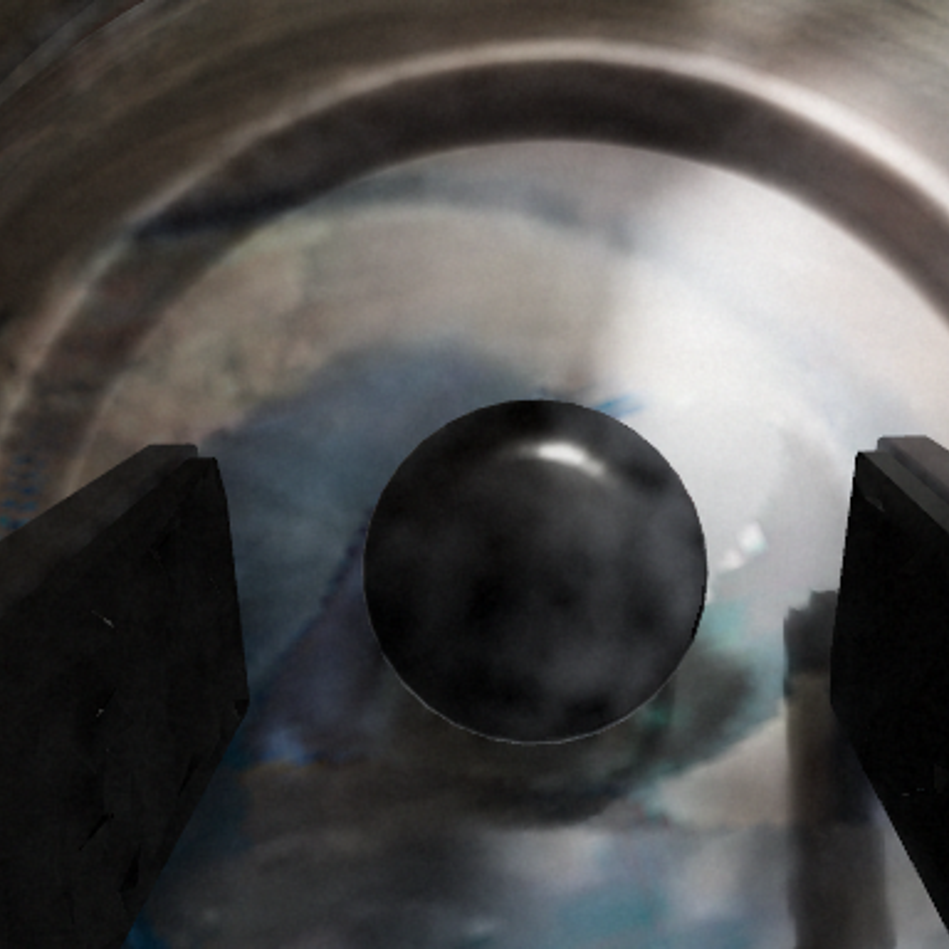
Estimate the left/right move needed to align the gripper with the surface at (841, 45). 33 millimetres to the right
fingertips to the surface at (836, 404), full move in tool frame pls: 31 millimetres to the right; 10 millimetres up; 22 millimetres forward
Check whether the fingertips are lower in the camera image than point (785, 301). yes
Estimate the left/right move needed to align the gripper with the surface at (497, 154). 5 millimetres to the left
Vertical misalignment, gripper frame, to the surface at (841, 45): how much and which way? 46 millimetres up
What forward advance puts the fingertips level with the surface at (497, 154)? approximately 38 millimetres
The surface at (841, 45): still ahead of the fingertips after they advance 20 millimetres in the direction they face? yes
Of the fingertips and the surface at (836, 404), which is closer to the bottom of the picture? the fingertips
